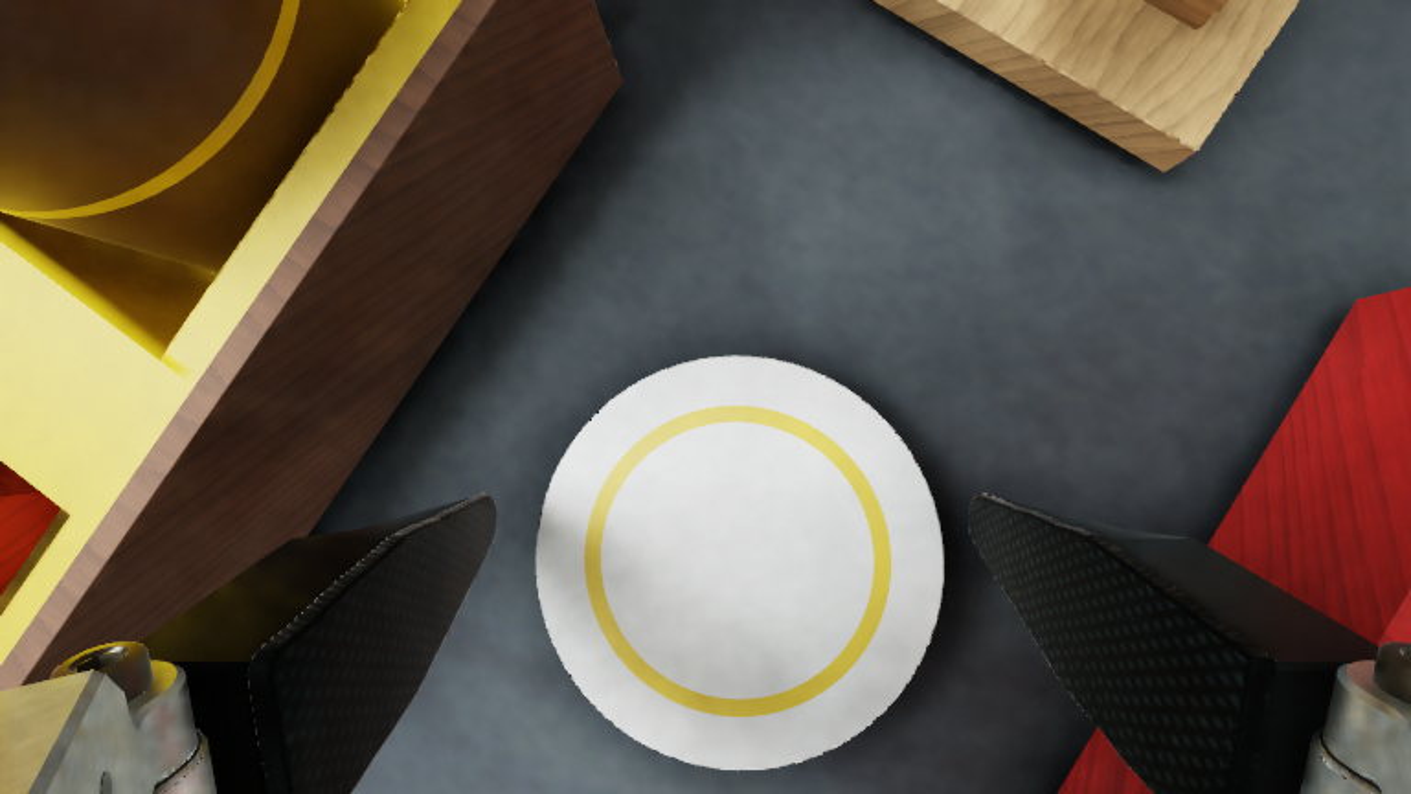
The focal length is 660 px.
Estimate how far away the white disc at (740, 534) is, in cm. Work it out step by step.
True span ≈ 7.2 cm
Opposite edges: (740, 356), (740, 770)
Apparent span = 770 - 356 = 414 px
Depth = focal length · true span / apparent span = 660 · 7.2 / 414 = 11.5 cm
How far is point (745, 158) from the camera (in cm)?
14.0
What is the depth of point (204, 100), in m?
0.077
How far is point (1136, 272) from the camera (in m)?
0.133
